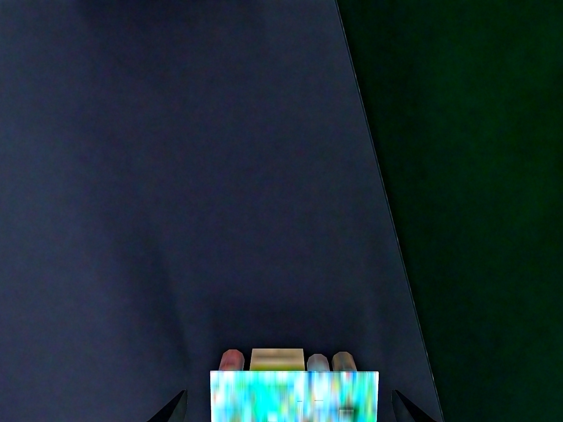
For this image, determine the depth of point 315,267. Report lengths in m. Point 315,267 sits about 0.183 m away.
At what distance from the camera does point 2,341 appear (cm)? Roughly 19.0 cm from the viewpoint.
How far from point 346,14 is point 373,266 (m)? I'd say 0.103 m.
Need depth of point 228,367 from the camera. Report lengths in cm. Somewhere near 17.3 cm.
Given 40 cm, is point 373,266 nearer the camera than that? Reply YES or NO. YES.
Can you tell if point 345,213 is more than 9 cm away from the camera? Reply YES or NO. YES.
